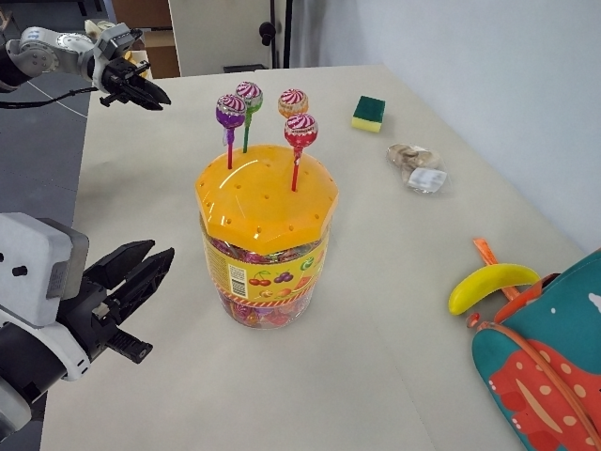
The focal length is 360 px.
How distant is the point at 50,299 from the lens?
202mm

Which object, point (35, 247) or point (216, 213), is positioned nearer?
point (35, 247)

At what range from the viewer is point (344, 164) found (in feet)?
2.424

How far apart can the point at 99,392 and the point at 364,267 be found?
389mm

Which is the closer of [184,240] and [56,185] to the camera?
[184,240]

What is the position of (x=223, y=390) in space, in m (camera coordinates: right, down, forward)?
(-0.091, 0.197, 0.426)

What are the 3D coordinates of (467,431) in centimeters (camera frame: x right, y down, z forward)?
(19.4, 24.0, 41.5)

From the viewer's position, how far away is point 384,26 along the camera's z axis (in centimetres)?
105.0

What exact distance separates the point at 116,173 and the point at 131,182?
4.2 centimetres

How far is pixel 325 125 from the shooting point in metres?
0.835

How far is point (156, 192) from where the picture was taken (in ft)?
2.116

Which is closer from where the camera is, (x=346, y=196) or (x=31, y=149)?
(x=346, y=196)

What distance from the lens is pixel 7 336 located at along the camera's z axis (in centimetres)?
21.6

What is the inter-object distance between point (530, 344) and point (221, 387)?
1.172 ft

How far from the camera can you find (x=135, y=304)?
278 millimetres

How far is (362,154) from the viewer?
76.8 cm

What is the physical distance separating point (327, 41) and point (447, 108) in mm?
766
